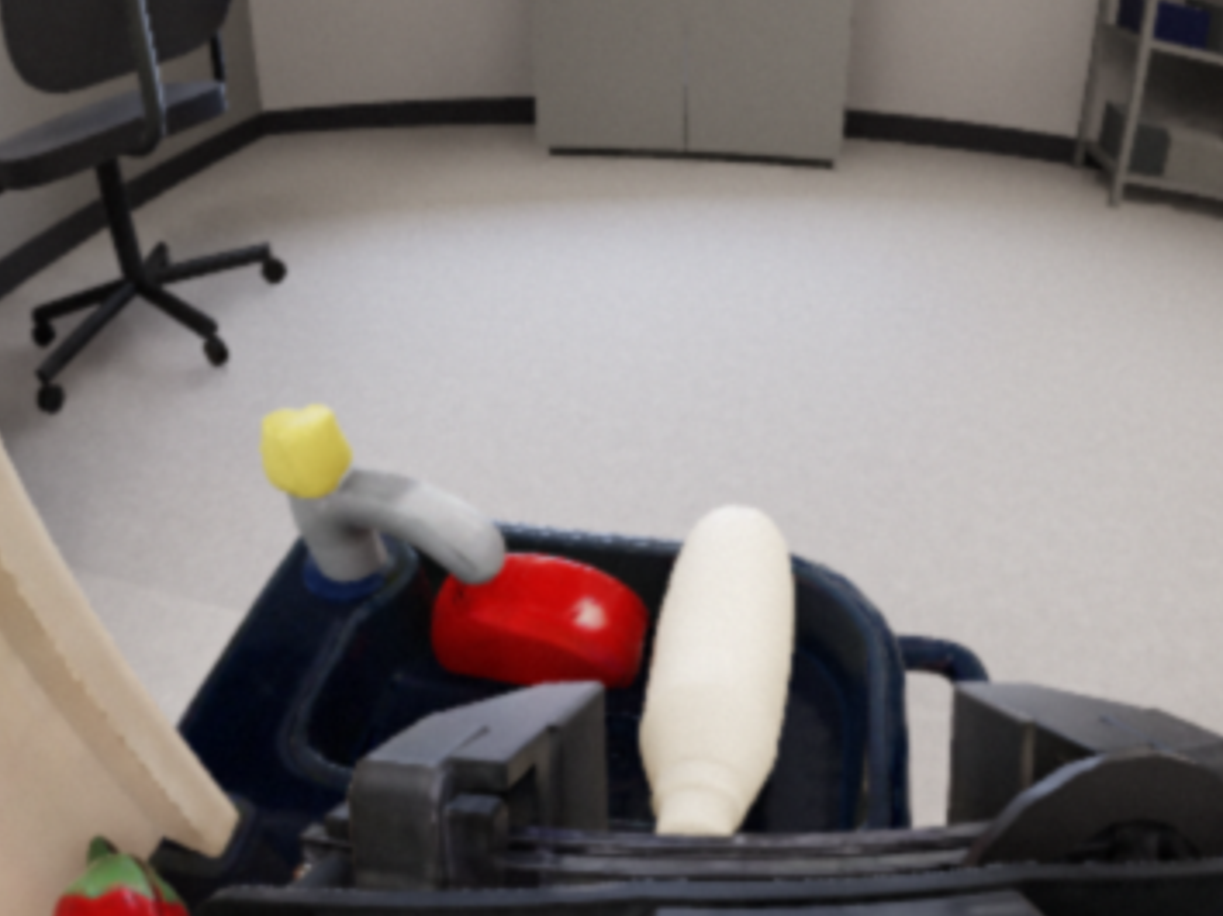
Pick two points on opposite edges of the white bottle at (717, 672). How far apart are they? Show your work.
Real span ≈ 2.8 cm
Opposite edges: (653, 661), (787, 684)
Span in pixels = √((787 − 653)² + (684 − 661)²) = 136 px
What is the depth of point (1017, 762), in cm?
8.2
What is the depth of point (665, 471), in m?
1.116
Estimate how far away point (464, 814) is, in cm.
6.2
